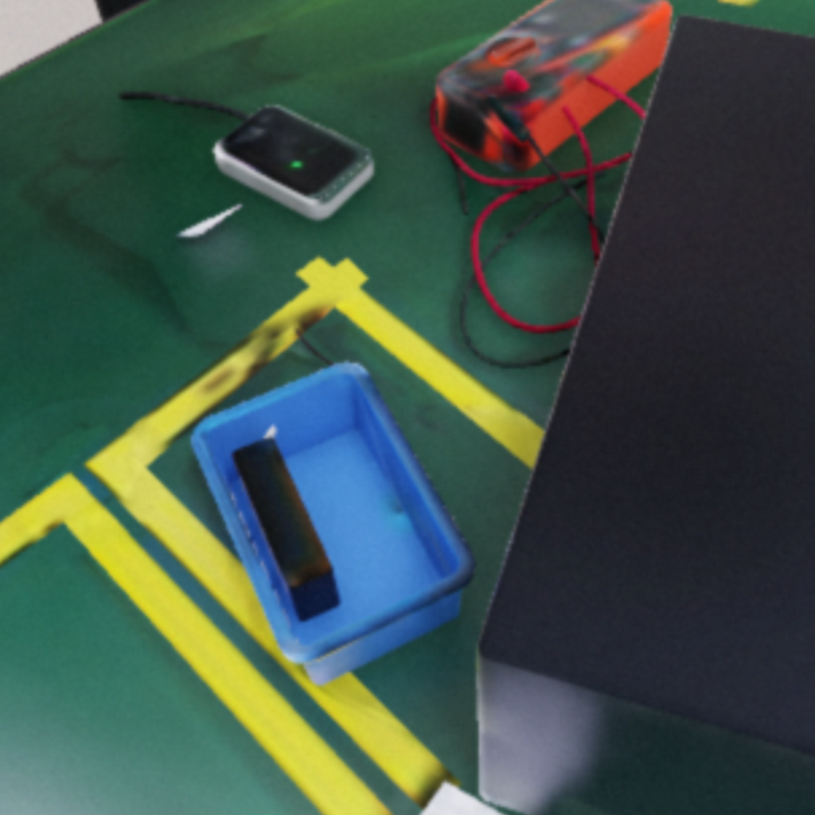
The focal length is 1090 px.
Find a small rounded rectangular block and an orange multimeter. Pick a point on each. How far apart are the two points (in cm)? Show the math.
Small rounded rectangular block: pixel (267, 151), depth ≈ 76.1 cm
Orange multimeter: pixel (525, 65), depth ≈ 76.7 cm
Difference in the image plane ≈ 19.1 cm
Depth difference = 76.7 - 76.1 = 0.6 cm
Total distance = √(difference in the image plane² + depth difference²) = √(19.1² + 0.6²) = 19.1 cm
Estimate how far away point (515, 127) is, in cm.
72.5
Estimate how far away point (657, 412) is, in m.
0.429
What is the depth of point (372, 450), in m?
0.619
